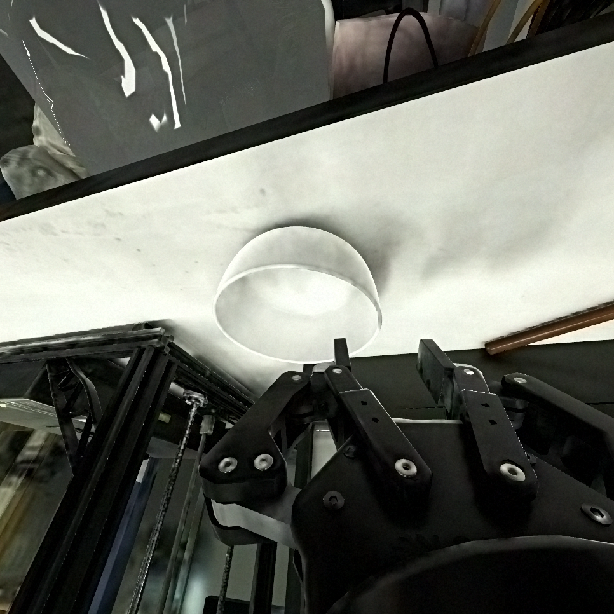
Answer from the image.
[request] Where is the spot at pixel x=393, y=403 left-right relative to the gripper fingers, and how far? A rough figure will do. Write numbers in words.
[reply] right by four centimetres
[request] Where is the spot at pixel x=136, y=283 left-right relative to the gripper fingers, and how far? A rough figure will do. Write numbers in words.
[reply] left by twenty centimetres
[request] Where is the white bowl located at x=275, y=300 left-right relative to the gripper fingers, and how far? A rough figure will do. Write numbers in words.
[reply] left by eight centimetres
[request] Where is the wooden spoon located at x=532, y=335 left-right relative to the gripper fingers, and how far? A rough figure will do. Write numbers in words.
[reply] right by sixteen centimetres
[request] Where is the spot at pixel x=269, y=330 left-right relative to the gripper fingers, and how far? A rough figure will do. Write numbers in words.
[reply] left by nine centimetres
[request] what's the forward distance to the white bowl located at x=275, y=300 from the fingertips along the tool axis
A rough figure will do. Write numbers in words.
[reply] eight centimetres
